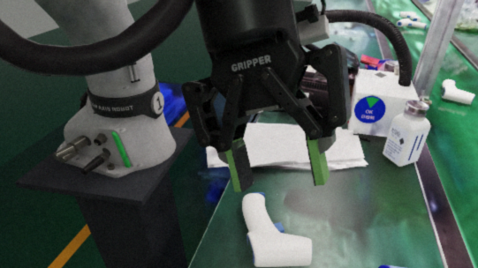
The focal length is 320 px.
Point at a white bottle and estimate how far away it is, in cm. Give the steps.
Location: (401, 137)
Edge pixels: (398, 166), (412, 120)
Size in pixels = sqrt((412 - 398)**2 + (166 - 120)**2) = 48 px
Real size ~ 9.7 cm
Depth = focal length * real size / size in pixels = 320 * 9.7 / 48 = 64.7 cm
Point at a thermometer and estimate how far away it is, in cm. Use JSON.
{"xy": [258, 221], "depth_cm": 46.5}
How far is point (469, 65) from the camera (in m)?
1.247
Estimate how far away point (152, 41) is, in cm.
20.8
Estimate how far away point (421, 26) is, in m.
1.697
